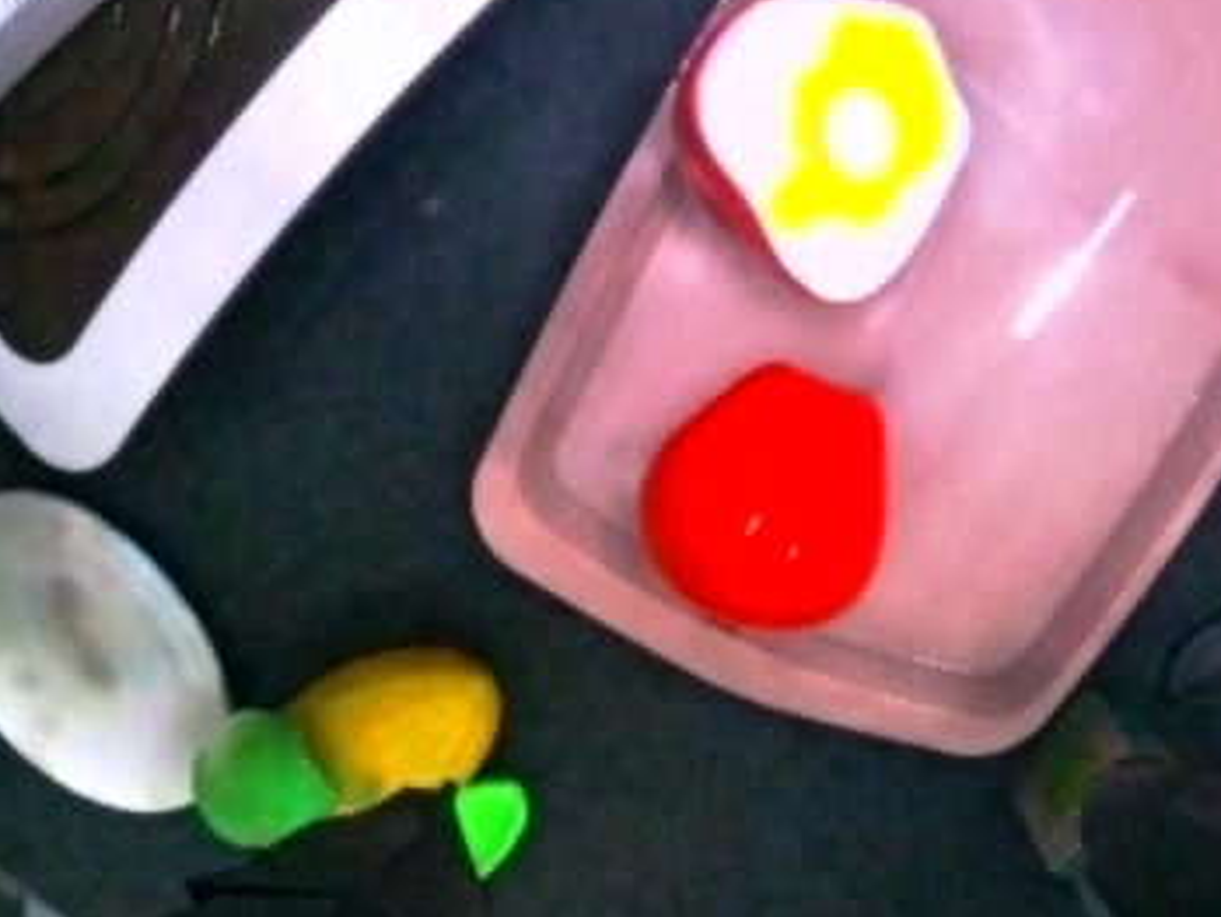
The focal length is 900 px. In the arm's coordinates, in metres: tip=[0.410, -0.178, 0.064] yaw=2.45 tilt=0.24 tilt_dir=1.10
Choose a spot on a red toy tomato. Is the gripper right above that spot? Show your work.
Red toy tomato: at (750, 554)
Where the gripper would land: (737, 535)
Gap right in the image ≈ 0.002 m
Gap up in the image ≈ -0.004 m
Image right, in the arm's axes = (cos(yaw), sin(yaw)) = (cos(2.45), sin(2.45)) = (-0.770, 0.638)
Image up, in the arm's axes = (-sin(yaw), cos(yaw)) = (-0.638, -0.770)
Move = gap right · image right + gap up · image up = 0.002 · (-0.770, 0.638) + (-0.004) · (-0.638, -0.770) = (0.001, 0.004) m
Goal = tip + move = (0.410, -0.178) + (0.001, 0.004) = (0.411, -0.174) m
Length of the move = √(0.001² + 0.004²) = 0.004 m
Lined up (within 0.02 m)? 0.004 < 0.02, so yes
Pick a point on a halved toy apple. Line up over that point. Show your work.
Halved toy apple: at (802, 162)
Where the gripper would land: (737, 535)
Gap right in the image ≈ 0.010 m
Gap up in the image ≈ 0.066 m
Image right, in the arm's axes = (cos(yaw), sin(yaw)) = (cos(2.45), sin(2.45)) = (-0.770, 0.638)
Image up, in the arm's axes = (-sin(yaw), cos(yaw)) = (-0.638, -0.770)
Move = gap right · image right + gap up · image up = 0.010 · (-0.770, 0.638) + 0.066 · (-0.638, -0.770) = (-0.050, -0.044) m
Goal = tip + move = (0.410, -0.178) + (-0.050, -0.044) = (0.360, -0.222) m
Length of the move = √((-0.050)² + (-0.044)²) = 0.067 m
Lined up to begin with (within 0.02 m)? 0.067 ≥ 0.02, so no
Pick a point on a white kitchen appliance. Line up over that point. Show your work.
White kitchen appliance: at (138, 208)
Where the gripper would land: (737, 535)
Gap right in the image ≈ -0.108 m
Gap up in the image ≈ 0.063 m
Image right, in the arm's axes = (cos(yaw), sin(yaw)) = (cos(2.45), sin(2.45)) = (-0.770, 0.638)
Image up, in the arm's axes = (-sin(yaw), cos(yaw)) = (-0.638, -0.770)
Move = gap right · image right + gap up · image up = -0.108 · (-0.770, 0.638) + 0.063 · (-0.638, -0.770) = (0.043, -0.117) m
Goal = tip + move = (0.410, -0.178) + (0.043, -0.117) = (0.453, -0.295) m
Length of the move = √(0.043² + (-0.117)²) = 0.125 m
Lined up to begin with (within 0.02 m)? 0.125 ≥ 0.02, so no
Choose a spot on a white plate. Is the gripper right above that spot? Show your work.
White plate: at (85, 593)
Where the gripper would land: (737, 535)
Gap right in the image ≈ -0.166 m
Gap up in the image ≈ -0.035 m
Image right, in the arm's axes = (cos(yaw), sin(yaw)) = (cos(2.45), sin(2.45)) = (-0.770, 0.638)
Image up, in the arm's axes = (-sin(yaw), cos(yaw)) = (-0.638, -0.770)
Move = gap right · image right + gap up · image up = -0.166 · (-0.770, 0.638) + (-0.035) · (-0.638, -0.770) = (0.150, -0.079) m
Goal = tip + move = (0.410, -0.178) + (0.150, -0.079) = (0.560, -0.257) m
Length of the move = √(0.150² + (-0.079)²) = 0.170 m
Lined up (within 0.02 m)? 0.170 ≥ 0.02, so no
